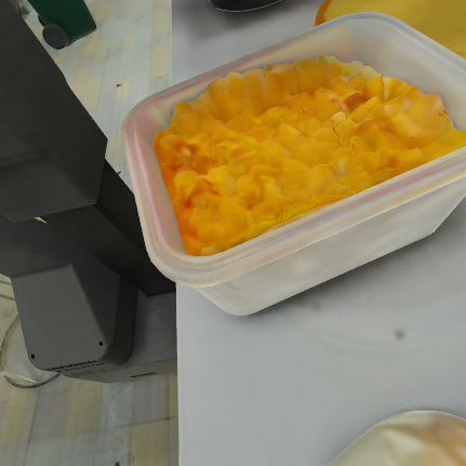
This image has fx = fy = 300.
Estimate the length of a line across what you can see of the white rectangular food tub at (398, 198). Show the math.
Physical size ≈ 17.0 cm
Edge pixels: (278, 42), (375, 259)
Size in the image = √((375 − 278)² + (259 − 42)²) = 238 px
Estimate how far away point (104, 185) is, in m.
0.561
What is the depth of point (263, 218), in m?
0.158
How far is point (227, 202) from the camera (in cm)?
17.1
